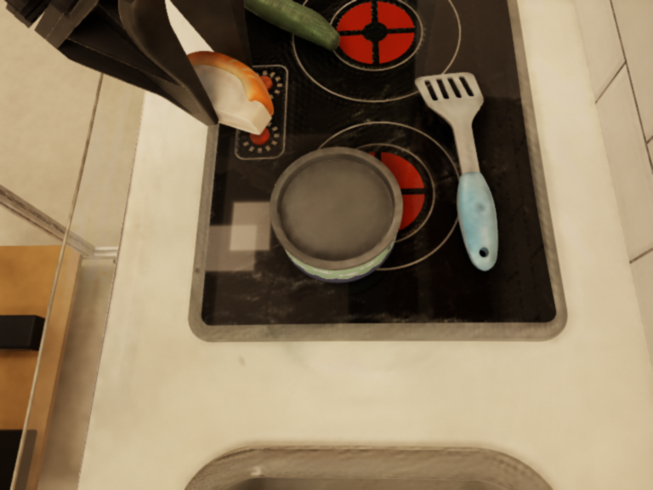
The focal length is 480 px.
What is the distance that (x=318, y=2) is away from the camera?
323 millimetres

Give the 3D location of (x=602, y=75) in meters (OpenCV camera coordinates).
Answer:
(0.158, -0.097, 0.278)

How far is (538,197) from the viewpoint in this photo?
26.3 centimetres

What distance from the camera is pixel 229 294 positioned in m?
0.26

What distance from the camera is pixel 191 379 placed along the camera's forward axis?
0.25m

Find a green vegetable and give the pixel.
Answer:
(286, 9)

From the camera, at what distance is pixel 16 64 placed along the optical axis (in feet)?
4.02

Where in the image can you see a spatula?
[482, 212]

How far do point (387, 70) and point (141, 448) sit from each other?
0.829 feet

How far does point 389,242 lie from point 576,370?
0.11 metres

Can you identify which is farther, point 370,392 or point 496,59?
point 496,59

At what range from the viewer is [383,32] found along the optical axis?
31.1 centimetres

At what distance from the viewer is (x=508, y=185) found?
267 mm

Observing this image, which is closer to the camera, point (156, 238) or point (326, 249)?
point (326, 249)

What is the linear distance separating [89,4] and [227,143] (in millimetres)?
134

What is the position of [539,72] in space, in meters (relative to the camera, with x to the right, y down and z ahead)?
(0.130, -0.105, 0.296)

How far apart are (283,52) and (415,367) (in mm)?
210

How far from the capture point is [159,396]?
0.25 meters
